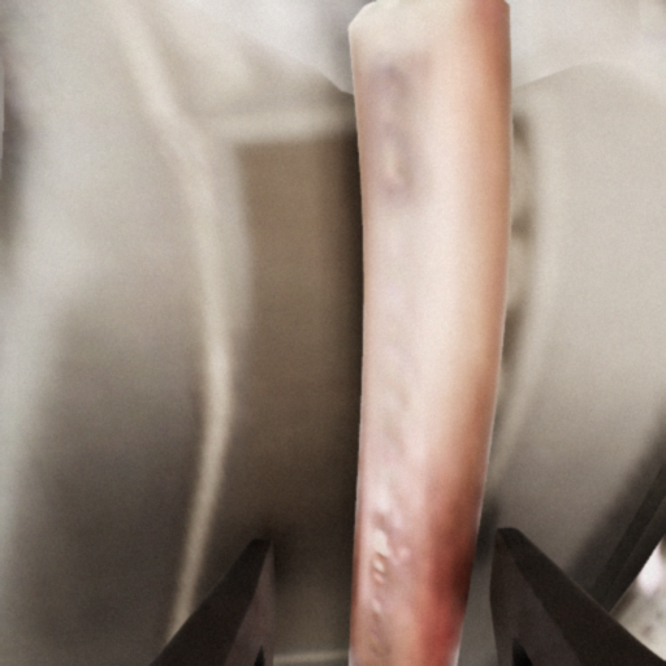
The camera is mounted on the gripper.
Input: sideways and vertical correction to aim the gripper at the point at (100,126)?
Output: 3.6 cm to the left, 6.4 cm up.
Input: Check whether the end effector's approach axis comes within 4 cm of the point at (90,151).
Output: No.
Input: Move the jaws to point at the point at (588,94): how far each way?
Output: 2.3 cm to the right, 6.8 cm up.
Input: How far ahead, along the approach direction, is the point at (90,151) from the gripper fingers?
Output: 0.7 cm.
